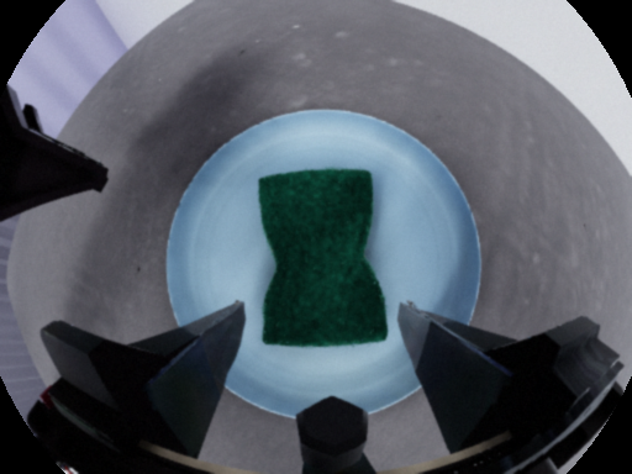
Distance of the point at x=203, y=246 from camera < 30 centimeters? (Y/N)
Y
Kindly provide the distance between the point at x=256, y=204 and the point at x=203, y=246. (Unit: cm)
4.7
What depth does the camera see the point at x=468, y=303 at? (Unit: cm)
12.0
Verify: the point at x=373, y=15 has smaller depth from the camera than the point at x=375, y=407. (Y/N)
N
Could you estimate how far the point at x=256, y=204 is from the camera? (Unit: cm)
15.9
